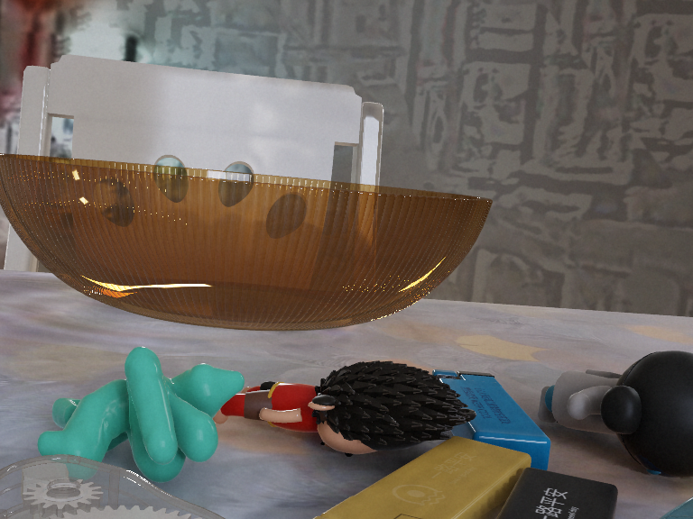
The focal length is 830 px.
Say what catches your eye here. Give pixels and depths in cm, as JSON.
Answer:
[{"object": "amber bowl", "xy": [347, 278], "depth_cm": 36.8}, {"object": "teal green toy", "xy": [107, 414], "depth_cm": 20.8}]

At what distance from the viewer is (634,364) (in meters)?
0.258

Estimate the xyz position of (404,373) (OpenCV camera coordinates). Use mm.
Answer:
(17, 33, 242)

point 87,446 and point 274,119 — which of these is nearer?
point 87,446

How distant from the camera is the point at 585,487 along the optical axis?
207 millimetres

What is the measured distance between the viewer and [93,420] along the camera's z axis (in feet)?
0.667

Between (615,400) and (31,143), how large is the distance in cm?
72.6

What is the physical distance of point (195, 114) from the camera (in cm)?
86.9

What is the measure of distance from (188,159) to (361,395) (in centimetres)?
66.8

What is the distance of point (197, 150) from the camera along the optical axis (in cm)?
86.9

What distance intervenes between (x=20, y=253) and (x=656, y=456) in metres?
0.708

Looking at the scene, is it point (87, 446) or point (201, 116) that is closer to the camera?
point (87, 446)

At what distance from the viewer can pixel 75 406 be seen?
0.221 metres

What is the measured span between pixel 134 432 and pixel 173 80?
708mm

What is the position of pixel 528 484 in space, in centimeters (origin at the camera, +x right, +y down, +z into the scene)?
(4.5, 5.6, 20.6)

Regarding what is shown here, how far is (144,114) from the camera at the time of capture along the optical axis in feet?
2.818

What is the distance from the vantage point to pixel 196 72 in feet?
2.855

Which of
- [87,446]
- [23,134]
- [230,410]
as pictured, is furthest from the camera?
[23,134]
